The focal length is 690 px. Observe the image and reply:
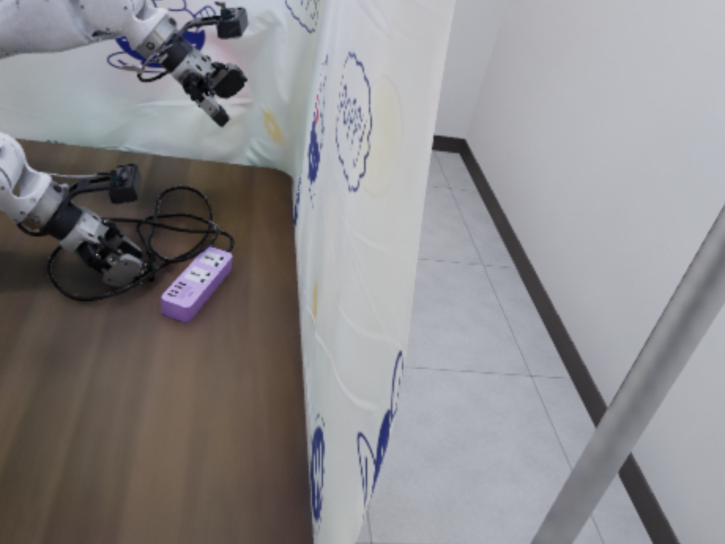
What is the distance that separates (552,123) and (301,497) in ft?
6.792

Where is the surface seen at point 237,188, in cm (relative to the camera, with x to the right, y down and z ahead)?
(-25.1, -16.7, 136.2)

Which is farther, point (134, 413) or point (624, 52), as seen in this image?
point (624, 52)

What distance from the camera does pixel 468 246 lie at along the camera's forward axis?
279.7 centimetres

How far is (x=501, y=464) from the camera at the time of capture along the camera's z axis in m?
1.907

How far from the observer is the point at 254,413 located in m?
0.906

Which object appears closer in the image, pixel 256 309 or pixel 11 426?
pixel 11 426

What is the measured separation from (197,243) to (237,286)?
0.125m

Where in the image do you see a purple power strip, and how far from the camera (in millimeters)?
(177, 298), 1010 millimeters

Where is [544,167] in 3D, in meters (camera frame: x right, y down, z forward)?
(0.679, -0.390, 2.590)

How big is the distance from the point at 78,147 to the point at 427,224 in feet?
5.674

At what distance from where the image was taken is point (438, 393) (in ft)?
6.824

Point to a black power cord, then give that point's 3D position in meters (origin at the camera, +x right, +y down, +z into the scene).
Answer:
[145,219], at (-0.385, -0.093, 1.204)

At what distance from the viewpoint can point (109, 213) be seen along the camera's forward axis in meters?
1.206

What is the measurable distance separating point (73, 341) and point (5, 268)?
199 mm

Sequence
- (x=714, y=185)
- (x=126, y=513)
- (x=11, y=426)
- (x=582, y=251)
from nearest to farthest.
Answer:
(x=126, y=513) → (x=11, y=426) → (x=714, y=185) → (x=582, y=251)

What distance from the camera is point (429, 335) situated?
2293mm

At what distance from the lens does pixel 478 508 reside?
5.818ft

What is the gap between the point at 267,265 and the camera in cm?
117.4
